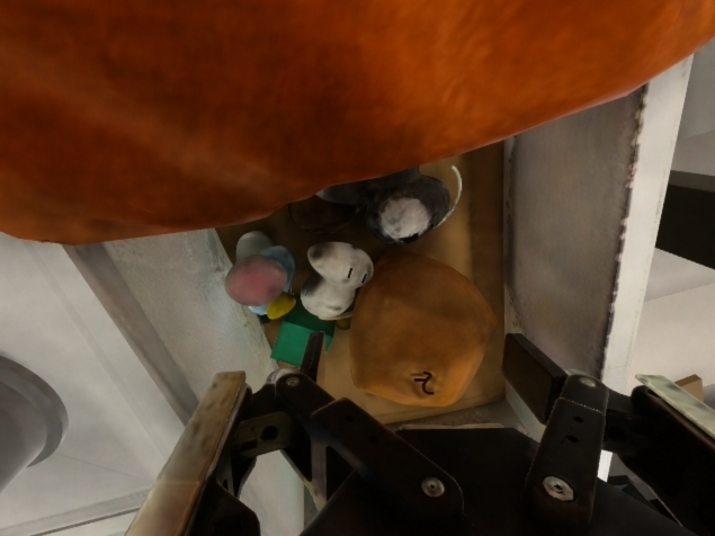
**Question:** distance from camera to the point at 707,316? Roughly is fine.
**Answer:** 89 cm

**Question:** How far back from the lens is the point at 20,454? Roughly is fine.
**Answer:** 9 cm

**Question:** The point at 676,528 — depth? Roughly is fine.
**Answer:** 7 cm

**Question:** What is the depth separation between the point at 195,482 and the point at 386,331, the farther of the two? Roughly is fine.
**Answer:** 7 cm

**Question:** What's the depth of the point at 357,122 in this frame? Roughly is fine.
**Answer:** 8 cm

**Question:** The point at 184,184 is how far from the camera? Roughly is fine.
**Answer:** 7 cm

